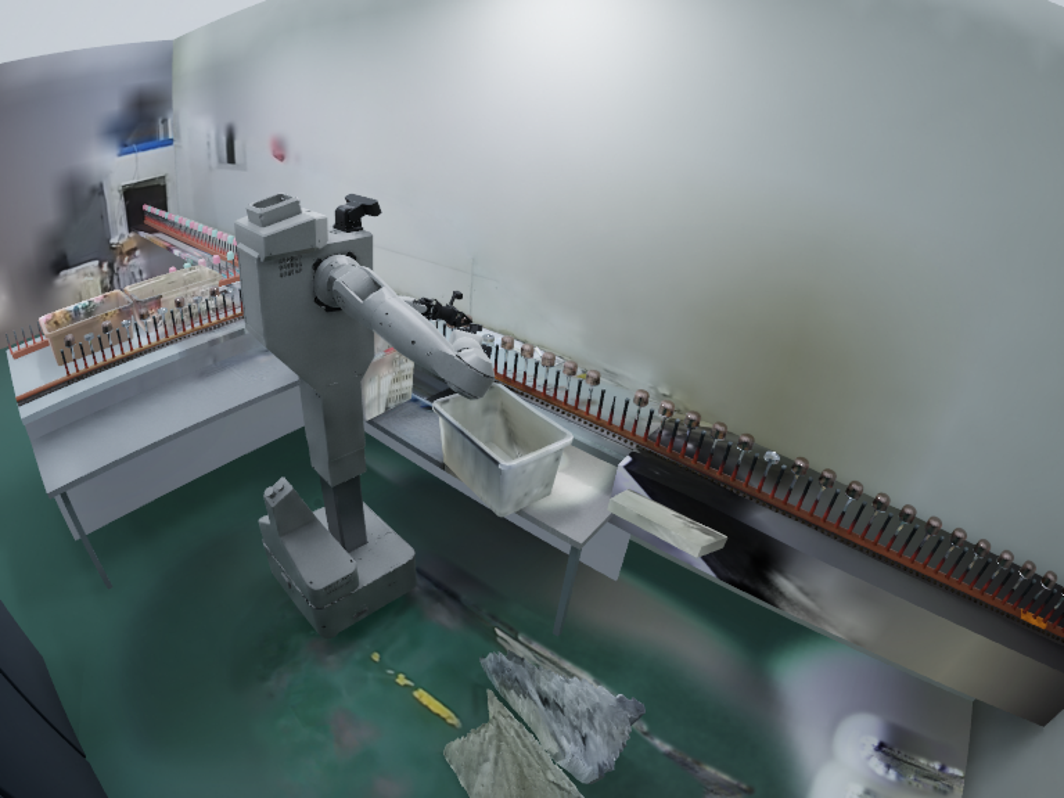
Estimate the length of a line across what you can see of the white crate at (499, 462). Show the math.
Real size ≈ 37.2 cm
Edges: (461, 479), (533, 407)
Size in pixels = √((533 − 461)² + (479 − 407)²) = 102 px
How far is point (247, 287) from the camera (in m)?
1.455
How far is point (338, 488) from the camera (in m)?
1.939
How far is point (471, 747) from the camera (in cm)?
161.2
